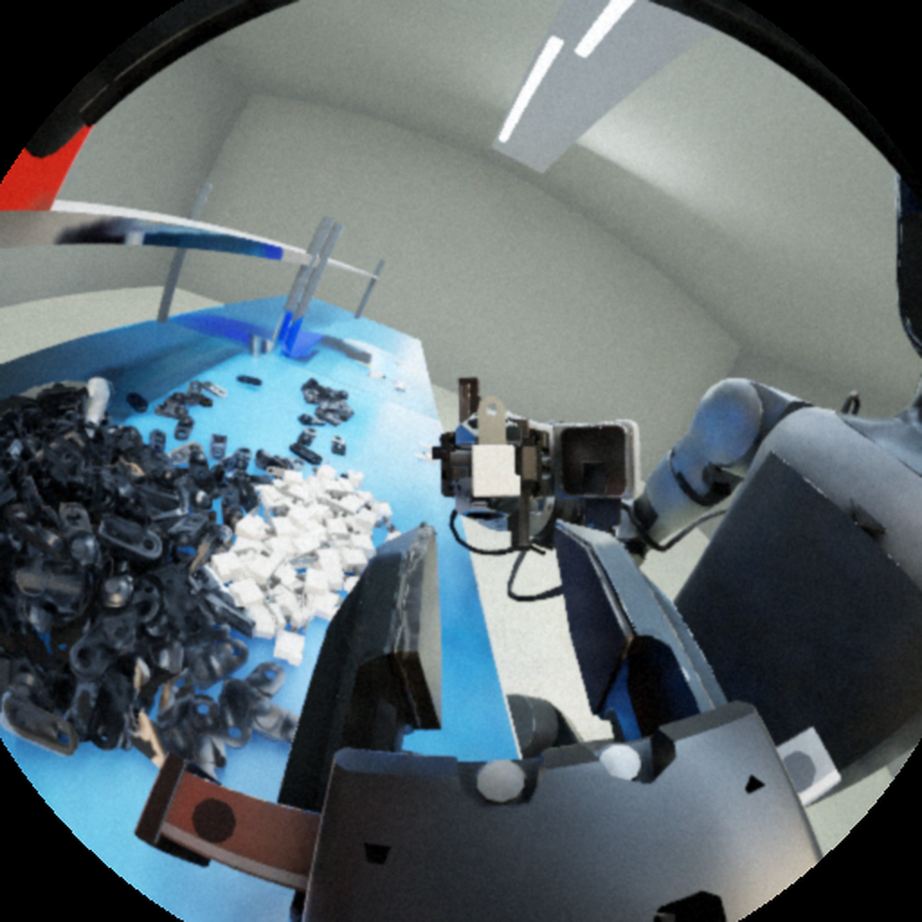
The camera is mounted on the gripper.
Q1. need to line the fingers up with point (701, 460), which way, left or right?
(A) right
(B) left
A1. A

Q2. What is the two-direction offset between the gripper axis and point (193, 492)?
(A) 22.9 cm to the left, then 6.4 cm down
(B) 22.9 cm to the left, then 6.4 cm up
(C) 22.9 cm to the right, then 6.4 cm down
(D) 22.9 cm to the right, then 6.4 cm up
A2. A

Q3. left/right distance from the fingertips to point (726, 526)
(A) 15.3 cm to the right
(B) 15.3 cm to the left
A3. A

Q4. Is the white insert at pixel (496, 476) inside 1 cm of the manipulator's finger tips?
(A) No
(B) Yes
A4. A

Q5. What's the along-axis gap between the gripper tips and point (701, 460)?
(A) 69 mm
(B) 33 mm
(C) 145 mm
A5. C

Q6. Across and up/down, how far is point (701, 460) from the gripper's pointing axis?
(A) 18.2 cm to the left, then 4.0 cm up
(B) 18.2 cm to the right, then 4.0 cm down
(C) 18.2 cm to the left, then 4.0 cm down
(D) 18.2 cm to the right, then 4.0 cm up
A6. B

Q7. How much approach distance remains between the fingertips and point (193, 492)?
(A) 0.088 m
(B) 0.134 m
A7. B

